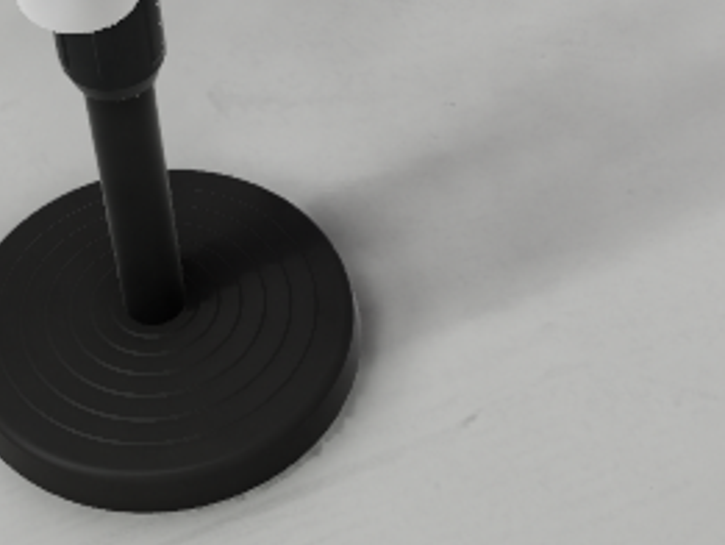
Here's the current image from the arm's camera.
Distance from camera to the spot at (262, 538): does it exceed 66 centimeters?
no
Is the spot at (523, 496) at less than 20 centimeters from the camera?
no
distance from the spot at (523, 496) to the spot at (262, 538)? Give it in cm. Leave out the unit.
6.9
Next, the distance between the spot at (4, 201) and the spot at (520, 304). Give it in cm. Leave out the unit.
15.8
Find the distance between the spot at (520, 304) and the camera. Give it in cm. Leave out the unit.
49.7
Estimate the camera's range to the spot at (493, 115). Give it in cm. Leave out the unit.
54.4
